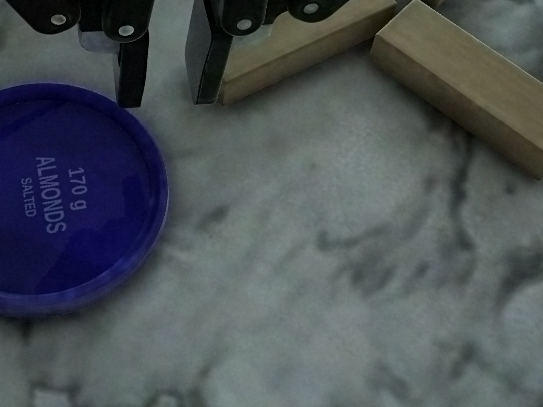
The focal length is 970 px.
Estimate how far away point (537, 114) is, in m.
0.34
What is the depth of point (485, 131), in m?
0.34
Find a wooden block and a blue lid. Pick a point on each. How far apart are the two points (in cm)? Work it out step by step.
Wooden block: at (502, 111), depth: about 33.6 cm
Blue lid: at (57, 166), depth: about 33.4 cm
Gap in the image plane: about 15.5 cm
Depth gap = 33.6 - 33.4 = 0.2 cm
Straight-line distance = sqrt(gap in the image plane^2 + depth gap^2) = sqrt(15.5^2 + 0.2^2) = 15.5 cm
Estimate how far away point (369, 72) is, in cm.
36.4
